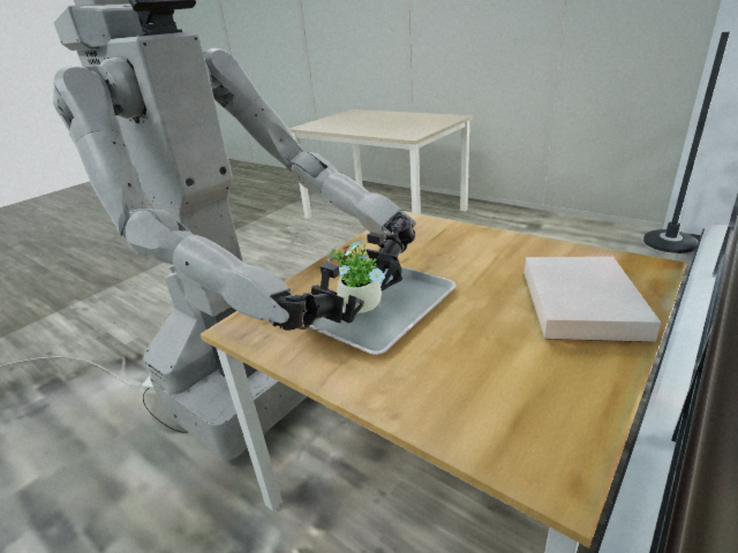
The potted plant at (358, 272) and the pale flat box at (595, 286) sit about 0.6 m from each other.
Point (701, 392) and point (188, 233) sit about 1.1 m from each other.
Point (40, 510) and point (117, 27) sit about 1.7 m from each other.
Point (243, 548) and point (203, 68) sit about 1.5 m from each other.
